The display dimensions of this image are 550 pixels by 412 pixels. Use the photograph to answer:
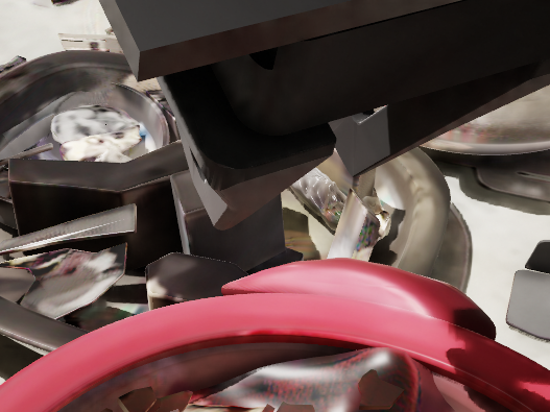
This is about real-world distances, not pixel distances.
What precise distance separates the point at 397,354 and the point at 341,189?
0.429ft

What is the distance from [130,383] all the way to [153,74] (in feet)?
0.562

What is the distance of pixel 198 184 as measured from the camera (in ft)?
0.749

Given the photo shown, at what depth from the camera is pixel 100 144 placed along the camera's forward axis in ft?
1.399

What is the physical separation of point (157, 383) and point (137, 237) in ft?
0.338

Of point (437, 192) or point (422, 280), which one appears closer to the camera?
point (422, 280)

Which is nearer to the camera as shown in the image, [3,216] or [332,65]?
[332,65]

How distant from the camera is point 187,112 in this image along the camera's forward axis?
0.158m

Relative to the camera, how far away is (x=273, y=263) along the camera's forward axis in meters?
0.387

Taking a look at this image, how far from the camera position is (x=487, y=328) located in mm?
297

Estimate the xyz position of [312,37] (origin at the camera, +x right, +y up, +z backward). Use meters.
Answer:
(0.005, 0.022, -0.138)

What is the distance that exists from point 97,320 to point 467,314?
141 millimetres

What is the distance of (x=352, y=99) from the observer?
0.159 meters

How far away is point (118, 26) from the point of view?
0.131 meters

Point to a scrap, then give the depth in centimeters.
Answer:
(84, 283), 35.5 centimeters

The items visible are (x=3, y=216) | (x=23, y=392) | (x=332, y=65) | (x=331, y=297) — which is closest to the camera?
(x=332, y=65)

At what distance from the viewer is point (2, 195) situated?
41.7cm

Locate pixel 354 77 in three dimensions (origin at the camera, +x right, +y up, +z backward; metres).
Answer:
(0.011, 0.018, -0.154)
